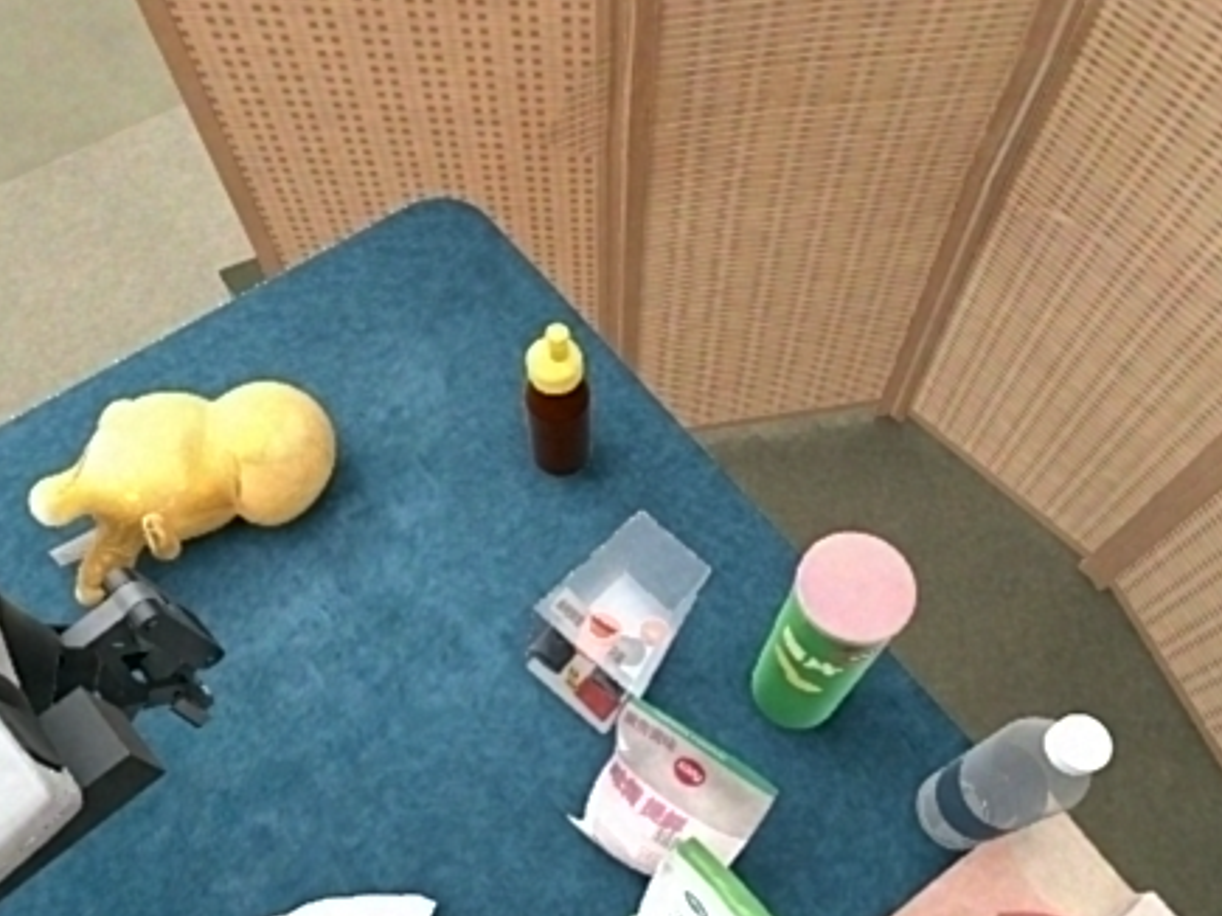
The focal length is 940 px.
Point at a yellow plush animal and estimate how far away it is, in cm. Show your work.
Location: (212, 467)
Edges: (150, 396), (208, 531)
Size in pixels = sqrt((208 - 150)^2 + (531 - 396)^2) = 147 px
True size ≈ 11.2 cm
Depth = focal length * true size / size in pixels = 940 * 11.2 / 147 = 71.6 cm
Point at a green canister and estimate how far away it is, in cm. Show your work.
Location: (802, 698)
Edges: (767, 644), (848, 689)
Size in pixels = sqrt((848 - 767)^2 + (689 - 644)^2) = 93 px
True size ≈ 6.3 cm
Depth = focal length * true size / size in pixels = 940 * 6.3 / 93 = 63.7 cm
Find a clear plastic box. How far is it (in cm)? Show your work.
Location: (596, 630)
Edges: (554, 690), (682, 544)
Size in pixels = sqrt((682 - 554)^2 + (690 - 544)^2) = 194 px
True size ≈ 15.2 cm
Depth = focal length * true size / size in pixels = 940 * 15.2 / 194 = 73.6 cm
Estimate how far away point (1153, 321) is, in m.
1.22
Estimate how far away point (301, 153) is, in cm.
110.2
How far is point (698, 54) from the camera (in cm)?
100.5
